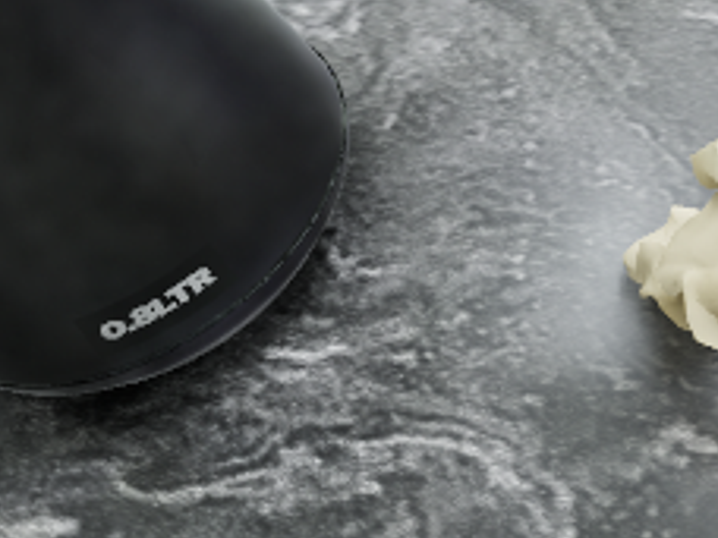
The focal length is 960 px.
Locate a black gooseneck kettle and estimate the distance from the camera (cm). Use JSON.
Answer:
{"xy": [11, 77], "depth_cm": 22.0}

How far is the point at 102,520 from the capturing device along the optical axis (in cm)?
26.4

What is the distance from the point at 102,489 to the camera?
270mm

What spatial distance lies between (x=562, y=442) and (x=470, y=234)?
0.234ft

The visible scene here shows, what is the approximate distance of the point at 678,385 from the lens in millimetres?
231

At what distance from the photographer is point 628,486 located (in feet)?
0.726

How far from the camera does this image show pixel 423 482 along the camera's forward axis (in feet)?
0.783

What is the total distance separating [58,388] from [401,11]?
18.0 centimetres

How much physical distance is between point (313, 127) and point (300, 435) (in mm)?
87

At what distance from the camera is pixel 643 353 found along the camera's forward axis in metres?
0.239

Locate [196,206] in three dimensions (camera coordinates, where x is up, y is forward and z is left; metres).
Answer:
(0.016, 0.248, 0.042)

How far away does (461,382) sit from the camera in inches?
9.90

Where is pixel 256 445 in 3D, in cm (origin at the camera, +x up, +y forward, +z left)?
(-4.7, 26.1, 2.7)

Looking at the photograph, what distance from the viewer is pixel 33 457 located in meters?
0.285
